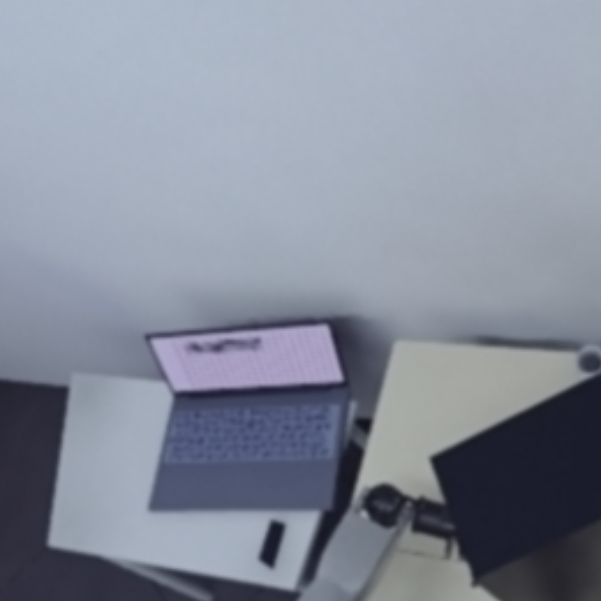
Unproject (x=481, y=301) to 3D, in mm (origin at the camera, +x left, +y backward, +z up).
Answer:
(-358, -2066, -2)

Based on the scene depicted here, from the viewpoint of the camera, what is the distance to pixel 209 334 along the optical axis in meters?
2.291

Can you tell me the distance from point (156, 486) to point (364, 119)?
1171 mm

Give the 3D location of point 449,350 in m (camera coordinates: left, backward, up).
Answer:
(-0.292, -2.061, -0.096)

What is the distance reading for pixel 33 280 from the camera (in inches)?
106.39

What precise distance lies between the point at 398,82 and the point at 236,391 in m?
1.138

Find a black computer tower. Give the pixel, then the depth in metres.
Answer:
(539, 505), 1.394 metres

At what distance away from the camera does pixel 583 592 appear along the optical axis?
1.551 meters

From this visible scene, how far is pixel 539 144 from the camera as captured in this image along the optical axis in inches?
59.26

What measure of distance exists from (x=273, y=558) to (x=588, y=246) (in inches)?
37.19

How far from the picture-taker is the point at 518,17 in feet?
4.147

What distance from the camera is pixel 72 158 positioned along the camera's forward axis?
199.4cm

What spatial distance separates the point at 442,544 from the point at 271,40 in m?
0.945

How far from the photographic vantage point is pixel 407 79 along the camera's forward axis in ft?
4.770

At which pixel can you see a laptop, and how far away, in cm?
[269, 451], 233.7 cm

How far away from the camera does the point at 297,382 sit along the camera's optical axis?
92.76 inches
